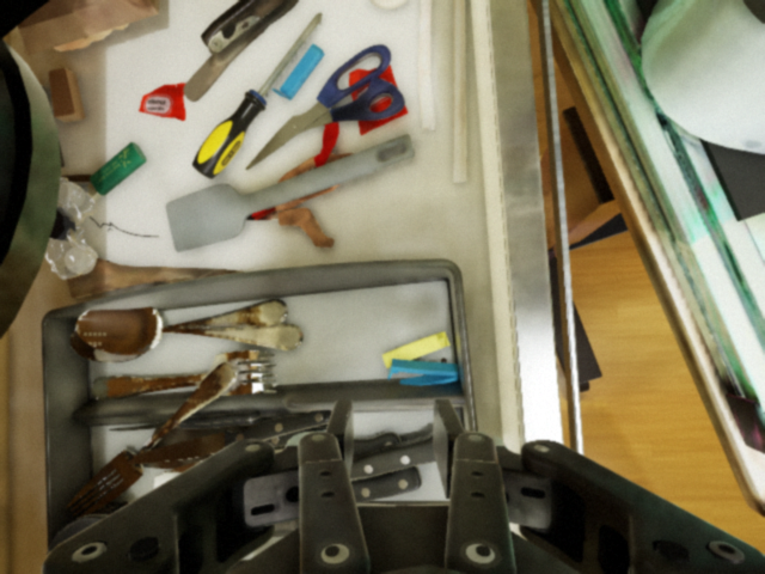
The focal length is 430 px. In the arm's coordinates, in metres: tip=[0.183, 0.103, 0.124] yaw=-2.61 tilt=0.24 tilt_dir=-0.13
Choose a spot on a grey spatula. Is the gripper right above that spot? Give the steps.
Grey spatula: pixel (202, 225)
Where the gripper would land: (430, 366)
Gap right in the image ≈ -0.226 m
Gap up in the image ≈ 0.132 m
Image right, in the arm's axes = (cos(yaw), sin(yaw)) = (cos(-2.61), sin(-2.61)) = (-0.862, -0.507)
Image up, in the arm's axes = (-sin(yaw), cos(yaw)) = (0.507, -0.862)
Move = gap right · image right + gap up · image up = -0.226 · (-0.862, -0.507) + 0.132 · (0.507, -0.862) = (0.262, 0.001) m
New position = tip + move = (0.183, 0.103) + (0.262, 0.001) = (0.445, 0.104) m
Length of the move = √(0.262² + 0.001²) = 0.262 m
Lined up (within 0.02 m)? 0.262 ≥ 0.02, so no
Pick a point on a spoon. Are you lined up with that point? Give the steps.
Spoon: pixel (108, 330)
Where the gripper would land: (430, 366)
Gap right in the image ≈ -0.317 m
Gap up in the image ≈ 0.027 m
Image right, in the arm's axes = (cos(yaw), sin(yaw)) = (cos(-2.61), sin(-2.61)) = (-0.862, -0.507)
Image up, in the arm's axes = (-sin(yaw), cos(yaw)) = (0.507, -0.862)
Move = gap right · image right + gap up · image up = -0.317 · (-0.862, -0.507) + 0.027 · (0.507, -0.862) = (0.287, 0.137) m
New position = tip + move = (0.183, 0.103) + (0.287, 0.137) = (0.470, 0.240) m
Length of the move = √(0.287² + 0.137²) = 0.318 m
Lined up (within 0.02 m)? 0.318 ≥ 0.02, so no
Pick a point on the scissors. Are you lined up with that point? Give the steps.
Scissors: pixel (298, 121)
Where the gripper would land: (430, 366)
Gap right in the image ≈ -0.129 m
Gap up in the image ≈ 0.232 m
Image right, in the arm's axes = (cos(yaw), sin(yaw)) = (cos(-2.61), sin(-2.61)) = (-0.862, -0.507)
Image up, in the arm's axes = (-sin(yaw), cos(yaw)) = (0.507, -0.862)
Move = gap right · image right + gap up · image up = -0.129 · (-0.862, -0.507) + 0.232 · (0.507, -0.862) = (0.229, -0.135) m
New position = tip + move = (0.183, 0.103) + (0.229, -0.135) = (0.412, -0.032) m
Length of the move = √(0.229² + (-0.135)²) = 0.266 m
Lined up (within 0.02 m)? 0.266 ≥ 0.02, so no
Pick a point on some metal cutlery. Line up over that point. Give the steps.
Metal cutlery: pixel (207, 390)
Where the gripper would land: (430, 366)
Gap right in the image ≈ -0.208 m
Gap up in the image ≈ -0.027 m
Image right, in the arm's axes = (cos(yaw), sin(yaw)) = (cos(-2.61), sin(-2.61)) = (-0.862, -0.507)
Image up, in the arm's axes = (-sin(yaw), cos(yaw)) = (0.507, -0.862)
Move = gap right · image right + gap up · image up = -0.208 · (-0.862, -0.507) + (-0.027) · (0.507, -0.862) = (0.166, 0.129) m
New position = tip + move = (0.183, 0.103) + (0.166, 0.129) = (0.349, 0.232) m
Length of the move = √(0.166² + 0.129²) = 0.210 m
Lined up before the move (within 0.02 m)? 0.210 ≥ 0.02, so no
